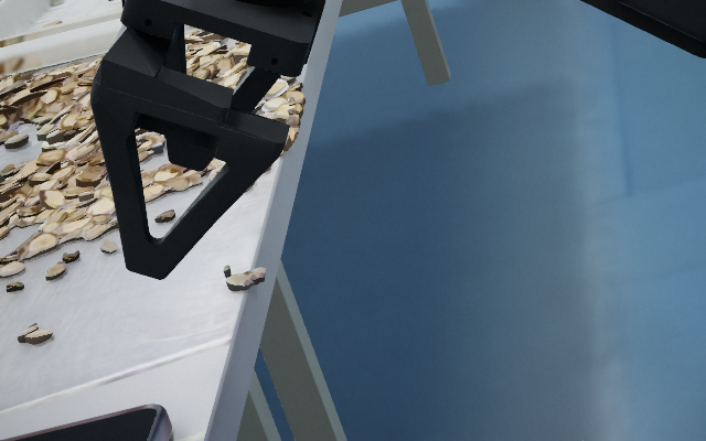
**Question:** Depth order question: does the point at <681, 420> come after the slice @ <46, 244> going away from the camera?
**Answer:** yes

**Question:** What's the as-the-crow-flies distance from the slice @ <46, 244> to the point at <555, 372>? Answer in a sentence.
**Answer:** Going straight from the slice @ <46, 244> to the point at <555, 372> covers 1.40 m.

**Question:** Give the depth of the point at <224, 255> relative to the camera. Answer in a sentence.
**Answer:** Seen from the camera, the point at <224, 255> lies at a depth of 1.02 m.

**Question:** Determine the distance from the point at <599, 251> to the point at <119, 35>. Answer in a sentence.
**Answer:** The direct distance between the point at <599, 251> and the point at <119, 35> works out to 2.04 m.

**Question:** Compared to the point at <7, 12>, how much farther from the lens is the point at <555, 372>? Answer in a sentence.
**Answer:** Depth-wise, the point at <555, 372> exceeds the point at <7, 12> by 0.88 m.

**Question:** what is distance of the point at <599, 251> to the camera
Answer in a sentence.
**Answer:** The distance from the camera to the point at <599, 251> comes out to 2.70 m.

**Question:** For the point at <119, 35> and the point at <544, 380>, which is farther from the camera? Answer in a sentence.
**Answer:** Of the point at <119, 35> and the point at <544, 380>, the one with the larger depth is the point at <544, 380>.

